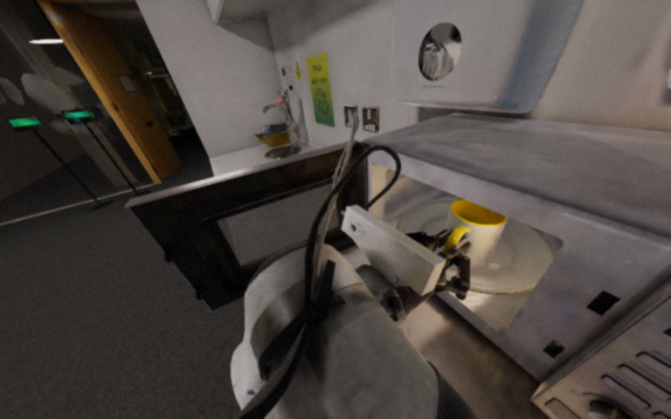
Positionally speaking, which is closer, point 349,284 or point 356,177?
point 349,284

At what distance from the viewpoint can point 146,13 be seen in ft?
3.07

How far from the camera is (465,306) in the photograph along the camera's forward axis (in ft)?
1.05

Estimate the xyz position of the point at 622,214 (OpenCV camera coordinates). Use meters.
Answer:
(0.210, 0.004, 0.151)

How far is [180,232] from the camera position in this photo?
0.30 m

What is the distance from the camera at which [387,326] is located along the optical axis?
0.13 meters

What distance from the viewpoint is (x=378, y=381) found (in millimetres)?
101

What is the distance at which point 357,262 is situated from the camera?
470 millimetres

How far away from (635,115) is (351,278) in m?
0.47

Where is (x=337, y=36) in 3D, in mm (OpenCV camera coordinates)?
(8, -620, 738)

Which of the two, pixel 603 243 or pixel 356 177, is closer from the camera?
pixel 603 243

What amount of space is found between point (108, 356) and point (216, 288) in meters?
1.62

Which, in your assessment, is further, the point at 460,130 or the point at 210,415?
the point at 210,415

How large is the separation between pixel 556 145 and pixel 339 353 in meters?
0.36

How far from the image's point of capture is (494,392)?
266mm

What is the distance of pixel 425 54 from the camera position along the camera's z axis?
0.38 metres

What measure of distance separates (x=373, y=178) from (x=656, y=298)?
33.1cm
